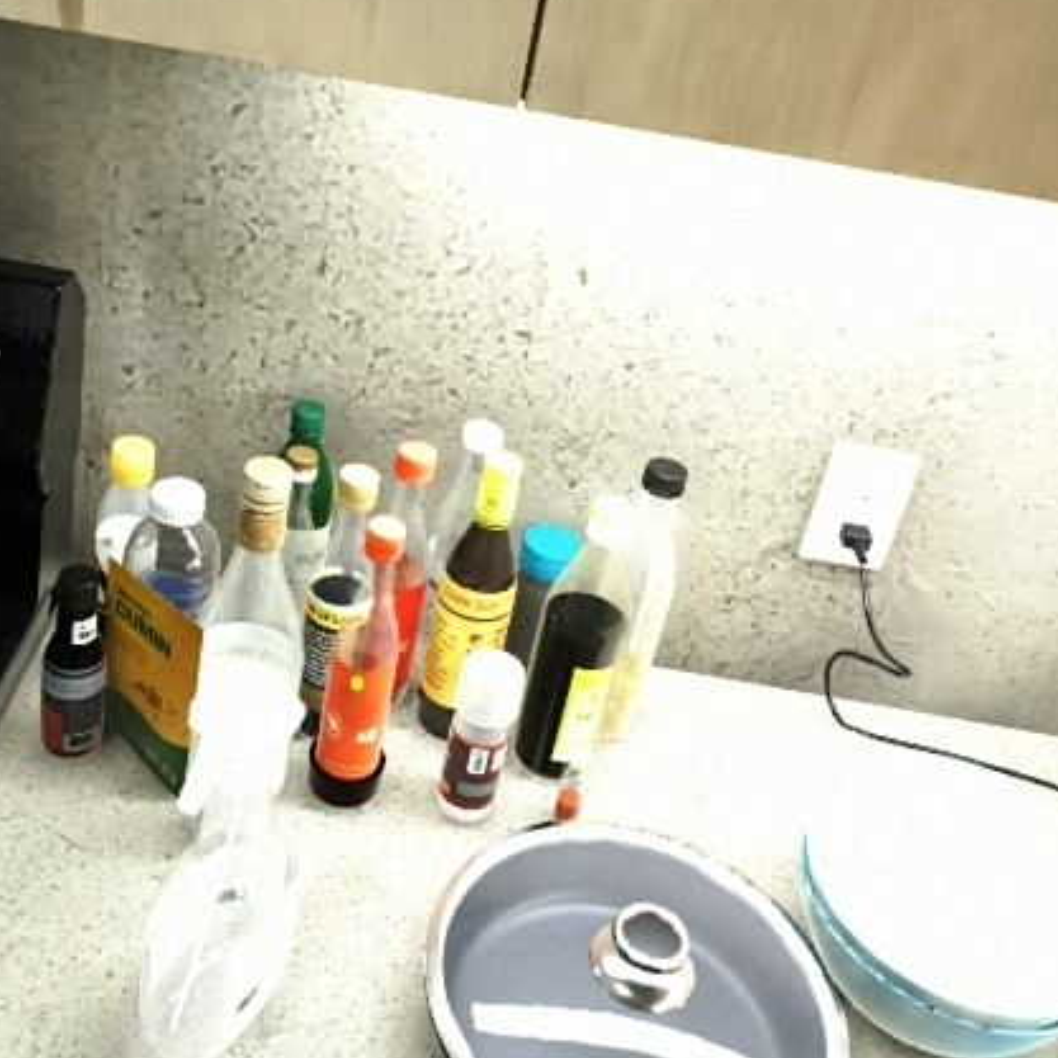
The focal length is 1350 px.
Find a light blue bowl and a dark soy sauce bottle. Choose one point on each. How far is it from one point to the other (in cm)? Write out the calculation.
Light blue bowl: at (1013, 950), depth ≈ 99.2 cm
Dark soy sauce bottle: at (572, 681), depth ≈ 106.0 cm
Difference in the image plane ≈ 36.6 cm
Depth difference = 106.0 - 99.2 = 6.8 cm
Distance = sqrt(difference in the image plane^2 + depth difference^2) = sqrt(36.6^2 + 6.8^2) = 37.2 cm
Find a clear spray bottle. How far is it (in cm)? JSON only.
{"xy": [209, 995], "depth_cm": 80.1}
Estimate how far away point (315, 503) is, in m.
1.138
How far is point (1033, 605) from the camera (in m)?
1.209
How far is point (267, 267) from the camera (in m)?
1.116
